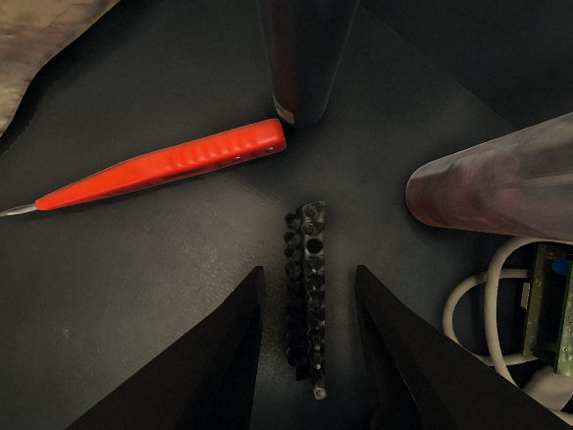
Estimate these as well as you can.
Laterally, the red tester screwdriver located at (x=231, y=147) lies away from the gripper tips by 3.4 cm left.
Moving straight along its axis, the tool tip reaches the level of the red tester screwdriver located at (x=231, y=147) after 3.1 cm.
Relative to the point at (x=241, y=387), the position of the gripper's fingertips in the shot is higher.
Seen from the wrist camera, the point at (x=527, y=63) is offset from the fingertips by 8.5 cm right.
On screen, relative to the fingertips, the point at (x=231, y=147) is higher.
